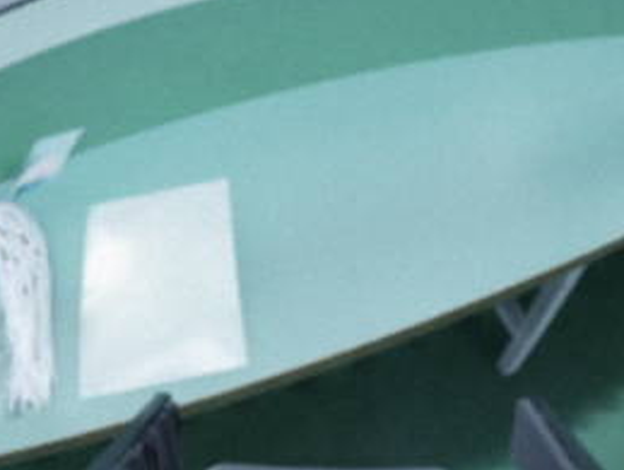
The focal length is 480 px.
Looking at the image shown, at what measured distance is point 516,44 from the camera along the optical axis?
0.738m

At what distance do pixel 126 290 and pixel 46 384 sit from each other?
0.415 ft

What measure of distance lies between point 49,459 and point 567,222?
1.342m

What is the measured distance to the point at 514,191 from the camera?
0.517m

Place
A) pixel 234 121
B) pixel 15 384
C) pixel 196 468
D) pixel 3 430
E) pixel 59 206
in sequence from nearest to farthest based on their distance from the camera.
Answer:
pixel 3 430, pixel 15 384, pixel 59 206, pixel 234 121, pixel 196 468

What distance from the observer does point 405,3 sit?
2.798ft

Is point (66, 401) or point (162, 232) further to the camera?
point (162, 232)

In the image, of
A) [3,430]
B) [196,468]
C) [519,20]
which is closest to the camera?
[3,430]

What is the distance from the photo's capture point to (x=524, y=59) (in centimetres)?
70.6

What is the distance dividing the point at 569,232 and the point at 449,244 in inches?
5.64

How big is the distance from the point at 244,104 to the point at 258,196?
18.7cm

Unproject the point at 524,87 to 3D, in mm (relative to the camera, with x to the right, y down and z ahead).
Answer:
(318, -226, 650)

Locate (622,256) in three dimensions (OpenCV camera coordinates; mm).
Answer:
(1028, 70, 1348)

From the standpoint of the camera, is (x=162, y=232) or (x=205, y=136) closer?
(x=162, y=232)

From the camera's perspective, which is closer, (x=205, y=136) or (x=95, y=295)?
(x=95, y=295)

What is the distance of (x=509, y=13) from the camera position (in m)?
0.823

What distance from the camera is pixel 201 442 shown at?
111.1 cm

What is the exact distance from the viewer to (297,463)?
1062 millimetres

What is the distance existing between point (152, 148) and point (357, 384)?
0.826 metres

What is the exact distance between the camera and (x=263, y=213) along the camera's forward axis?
523mm

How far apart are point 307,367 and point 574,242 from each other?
0.315 m

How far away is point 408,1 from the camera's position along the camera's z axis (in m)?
0.860

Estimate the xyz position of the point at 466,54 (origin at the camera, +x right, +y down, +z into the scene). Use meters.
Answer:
(0.249, -0.299, 0.717)
